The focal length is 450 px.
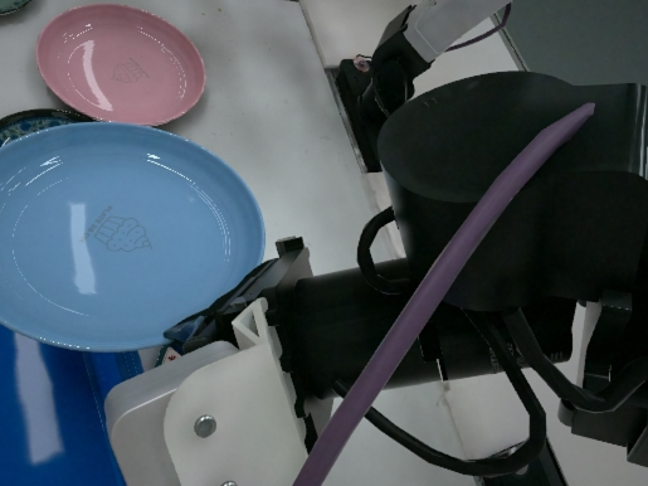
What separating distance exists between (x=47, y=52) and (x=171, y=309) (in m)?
0.434

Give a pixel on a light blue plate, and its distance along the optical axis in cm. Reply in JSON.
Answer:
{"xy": [107, 272], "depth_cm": 29.7}

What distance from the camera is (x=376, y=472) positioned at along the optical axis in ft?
1.623

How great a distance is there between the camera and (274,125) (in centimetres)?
64.6

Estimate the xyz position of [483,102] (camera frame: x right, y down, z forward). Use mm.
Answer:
(48, -43, 138)

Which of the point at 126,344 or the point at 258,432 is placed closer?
the point at 258,432

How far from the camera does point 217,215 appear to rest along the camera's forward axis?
360 millimetres

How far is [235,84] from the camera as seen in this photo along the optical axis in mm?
649

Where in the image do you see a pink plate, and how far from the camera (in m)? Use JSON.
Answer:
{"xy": [98, 58], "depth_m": 0.571}

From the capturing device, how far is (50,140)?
12.99 inches

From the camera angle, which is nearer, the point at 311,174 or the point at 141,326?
the point at 141,326

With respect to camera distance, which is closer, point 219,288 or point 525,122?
point 525,122

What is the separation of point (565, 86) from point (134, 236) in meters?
0.285

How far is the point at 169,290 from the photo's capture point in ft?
1.001

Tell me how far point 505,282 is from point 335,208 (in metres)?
0.492

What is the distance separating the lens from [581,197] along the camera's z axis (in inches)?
4.52

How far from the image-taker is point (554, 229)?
12.6 cm

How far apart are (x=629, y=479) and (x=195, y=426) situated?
725mm

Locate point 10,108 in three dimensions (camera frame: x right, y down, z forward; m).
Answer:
(-0.362, -0.155, 0.506)
